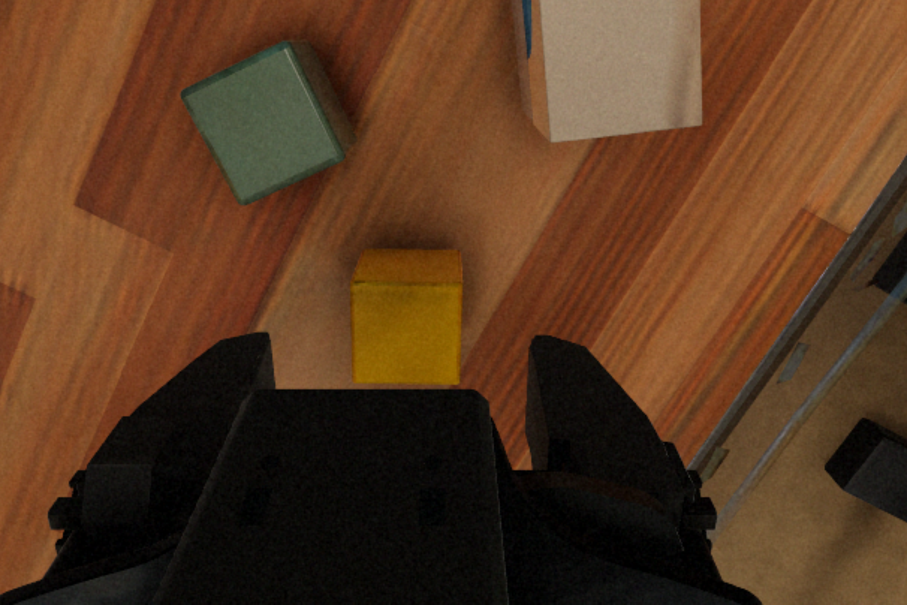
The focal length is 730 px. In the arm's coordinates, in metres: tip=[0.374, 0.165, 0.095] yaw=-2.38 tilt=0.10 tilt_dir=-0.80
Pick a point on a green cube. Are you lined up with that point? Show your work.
Green cube: at (276, 102)
Spot straight below the gripper: (410, 325)
Error right in the image ≈ -0.030 m
Error up in the image ≈ 0.054 m
Image right, in the arm's axes = (cos(yaw), sin(yaw)) = (cos(-2.38), sin(-2.38)) = (-0.724, -0.690)
Image up, in the arm's axes = (-sin(yaw), cos(yaw)) = (0.690, -0.724)
Move = error right · image right + error up · image up = -0.030 · (-0.724, -0.690) + 0.054 · (0.690, -0.724) = (0.059, -0.018) m
Target = tip + move = (0.374, 0.165) + (0.059, -0.018) = (0.433, 0.147) m
Length of the move = √(0.059² + (-0.018)²) = 0.062 m
Lined up (within 0.02 m)? 0.062 ≥ 0.02, so no
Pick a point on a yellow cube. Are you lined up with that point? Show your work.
Yellow cube: at (398, 303)
Spot straight below the gripper: (410, 325)
Error right in the image ≈ -0.002 m
Error up in the image ≈ 0.006 m
Image right, in the arm's axes = (cos(yaw), sin(yaw)) = (cos(-2.38), sin(-2.38)) = (-0.724, -0.690)
Image up, in the arm's axes = (-sin(yaw), cos(yaw)) = (0.690, -0.724)
Move = error right · image right + error up · image up = -0.002 · (-0.724, -0.690) + 0.006 · (0.690, -0.724) = (0.006, -0.003) m
Target = tip + move = (0.374, 0.165) + (0.006, -0.003) = (0.380, 0.162) m
Length of the move = √(0.006² + (-0.003)²) = 0.007 m
Lined up (within 0.02 m)? 0.007 < 0.02, so yes
